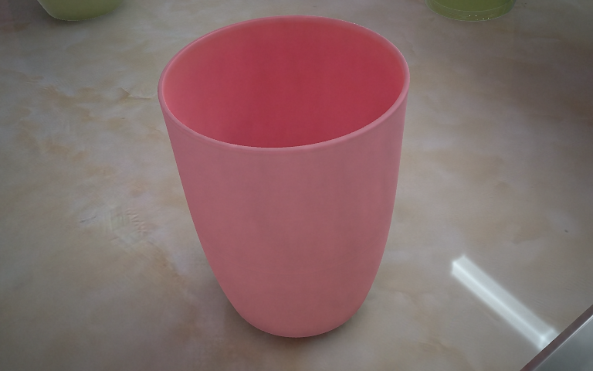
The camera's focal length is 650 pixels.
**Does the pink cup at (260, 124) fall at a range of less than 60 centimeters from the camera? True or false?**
True.

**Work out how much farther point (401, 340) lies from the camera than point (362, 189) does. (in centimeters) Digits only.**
5.3

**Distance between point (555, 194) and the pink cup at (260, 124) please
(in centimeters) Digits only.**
14.6

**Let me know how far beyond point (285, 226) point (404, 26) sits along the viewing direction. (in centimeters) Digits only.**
23.8

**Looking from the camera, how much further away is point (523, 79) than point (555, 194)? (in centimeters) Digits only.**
7.4

